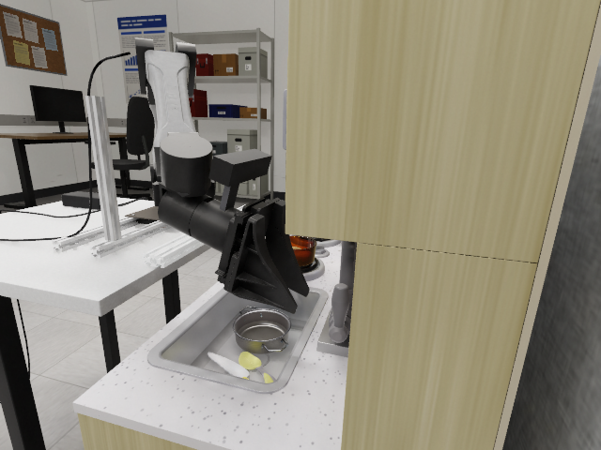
Before I do anything, I need to know how wide the silver metal pot located at <261, 324> is. In centimetres, please. Answer in JSON.
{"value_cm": 9.3}
Estimate the camera's range to the yellow handled knife located at <231, 365>. In centimetres, please. Answer in JSON.
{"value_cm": 50.4}
